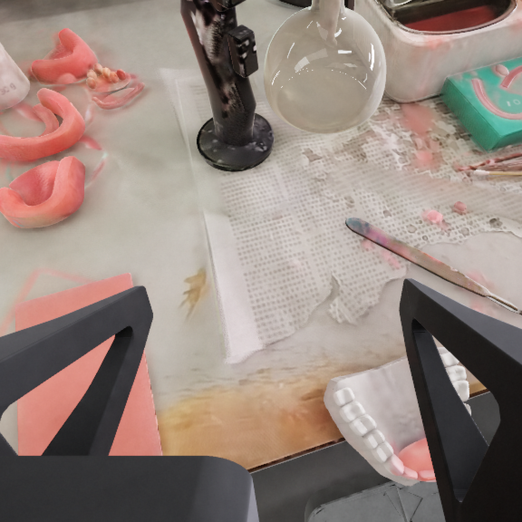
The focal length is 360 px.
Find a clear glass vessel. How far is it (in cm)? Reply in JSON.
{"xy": [324, 40], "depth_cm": 24.6}
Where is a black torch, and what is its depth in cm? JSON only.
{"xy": [225, 68], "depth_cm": 21.7}
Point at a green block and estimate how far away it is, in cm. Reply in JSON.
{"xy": [517, 89], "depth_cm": 29.3}
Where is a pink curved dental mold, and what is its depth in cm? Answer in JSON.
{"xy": [32, 200], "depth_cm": 25.8}
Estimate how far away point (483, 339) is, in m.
0.071
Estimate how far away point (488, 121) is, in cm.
27.6
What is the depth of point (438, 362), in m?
0.107
